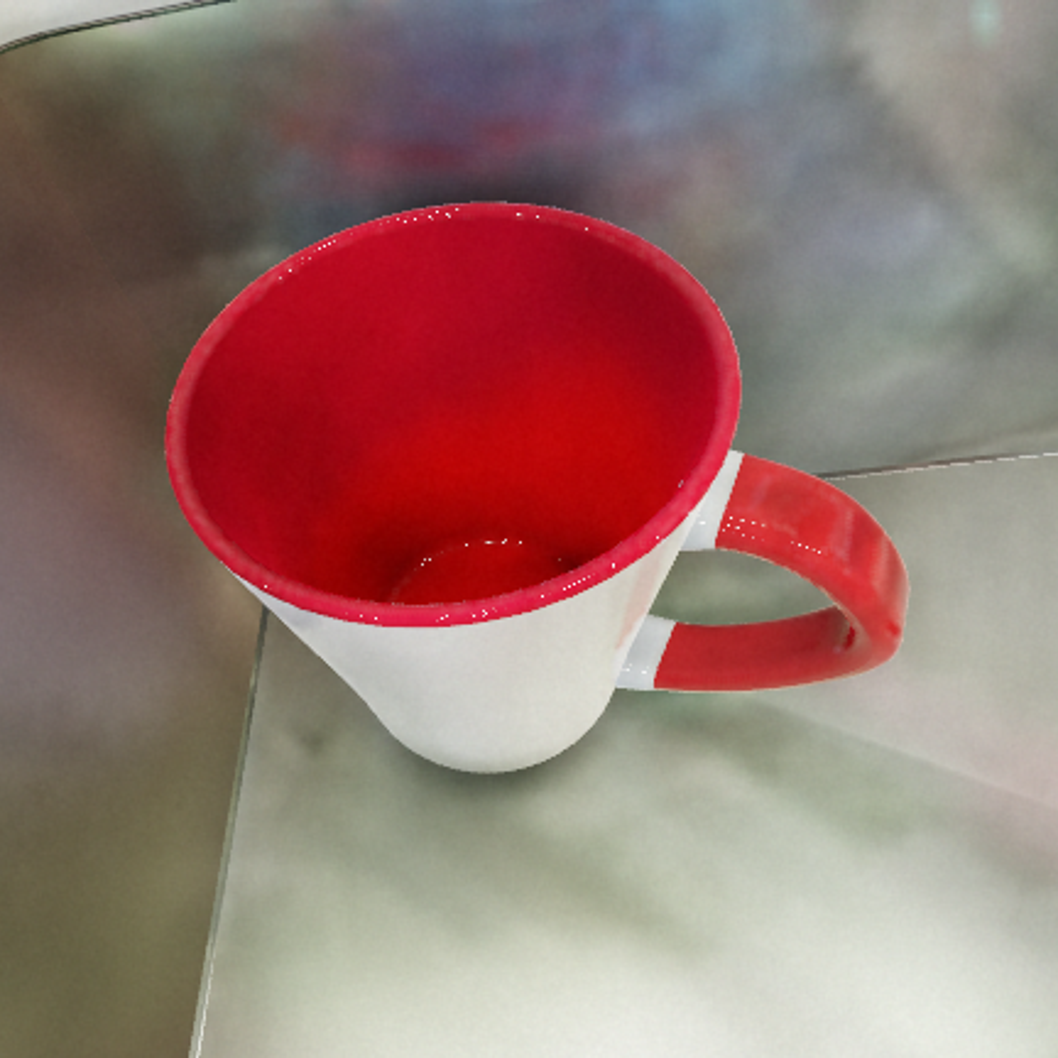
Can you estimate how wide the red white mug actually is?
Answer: ~0.076 m
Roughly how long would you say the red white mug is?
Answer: ~0.122 m
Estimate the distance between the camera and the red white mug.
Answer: ~0.160 m
